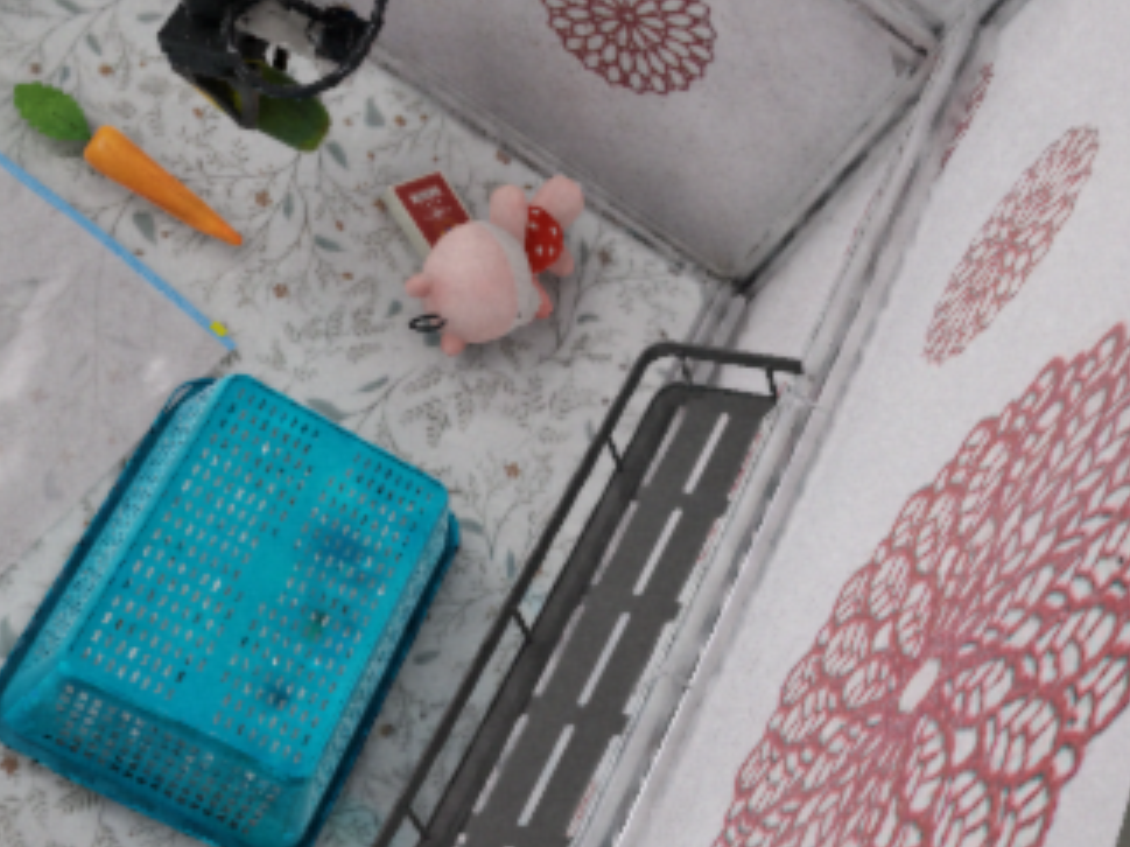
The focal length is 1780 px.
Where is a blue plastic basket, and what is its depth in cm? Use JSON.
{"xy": [295, 820], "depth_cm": 133.5}
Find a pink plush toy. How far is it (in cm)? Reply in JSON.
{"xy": [498, 271], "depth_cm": 154.0}
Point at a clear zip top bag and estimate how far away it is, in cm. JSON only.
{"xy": [36, 383], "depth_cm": 140.3}
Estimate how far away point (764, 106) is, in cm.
164.9
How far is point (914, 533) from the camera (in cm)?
91.3
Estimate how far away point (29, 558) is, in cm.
135.8
